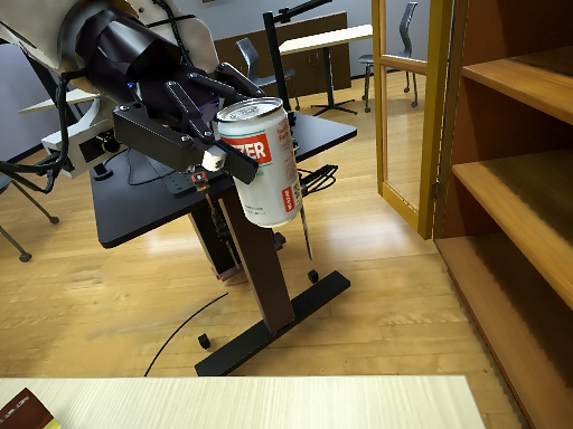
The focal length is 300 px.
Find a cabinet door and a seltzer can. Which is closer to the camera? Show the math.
Cabinet door: at (402, 125), depth ~ 116.1 cm
Seltzer can: at (247, 126), depth ~ 22.2 cm
Depths: 22.2 < 116.1
Closer: seltzer can
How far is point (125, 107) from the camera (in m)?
0.213
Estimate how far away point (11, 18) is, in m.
0.197
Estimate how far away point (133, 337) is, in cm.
126.8
